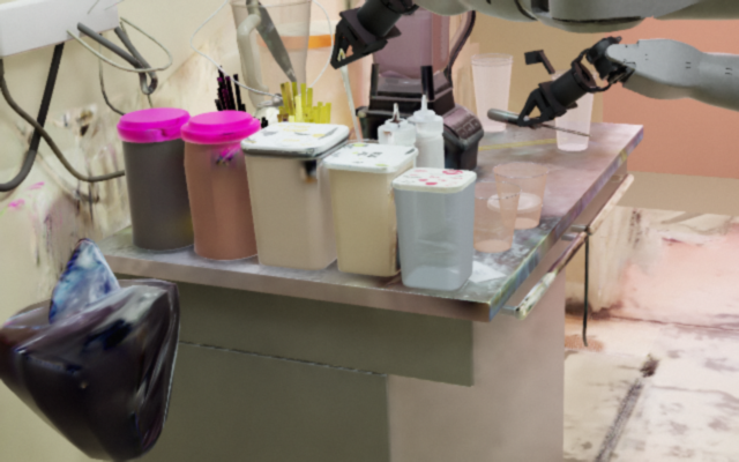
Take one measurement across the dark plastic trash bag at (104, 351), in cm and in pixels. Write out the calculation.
Real size ~ 26.8 cm
Edges: (47, 423), (163, 280)
Size in pixels = sqrt((163 - 47)**2 + (423 - 280)**2) = 184 px
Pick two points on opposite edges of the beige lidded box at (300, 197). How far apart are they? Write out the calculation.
Real size ~ 19.2 cm
Edges: (295, 151), (308, 270)
Size in pixels = sqrt((308 - 295)**2 + (270 - 151)**2) = 120 px
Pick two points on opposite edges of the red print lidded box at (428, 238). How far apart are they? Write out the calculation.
Real size ~ 11.4 cm
Edges: (398, 241), (473, 234)
Size in pixels = sqrt((473 - 398)**2 + (241 - 234)**2) = 75 px
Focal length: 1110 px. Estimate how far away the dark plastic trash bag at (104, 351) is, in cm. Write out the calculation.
Depth = focal length * real size / size in pixels = 1110 * 26.8 / 184 = 161.7 cm
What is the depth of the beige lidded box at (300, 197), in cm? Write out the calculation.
Depth = focal length * real size / size in pixels = 1110 * 19.2 / 120 = 177.6 cm
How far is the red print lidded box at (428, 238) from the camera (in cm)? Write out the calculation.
Depth = focal length * real size / size in pixels = 1110 * 11.4 / 75 = 168.7 cm
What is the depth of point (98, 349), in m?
1.509
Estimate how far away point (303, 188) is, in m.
1.678
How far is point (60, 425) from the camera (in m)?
1.546
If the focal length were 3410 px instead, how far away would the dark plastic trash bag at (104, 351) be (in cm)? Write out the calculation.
Depth = focal length * real size / size in pixels = 3410 * 26.8 / 184 = 496.7 cm
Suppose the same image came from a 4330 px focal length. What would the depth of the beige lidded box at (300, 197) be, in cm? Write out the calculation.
Depth = focal length * real size / size in pixels = 4330 * 19.2 / 120 = 692.8 cm
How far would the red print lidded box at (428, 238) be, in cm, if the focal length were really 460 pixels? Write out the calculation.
Depth = focal length * real size / size in pixels = 460 * 11.4 / 75 = 69.9 cm
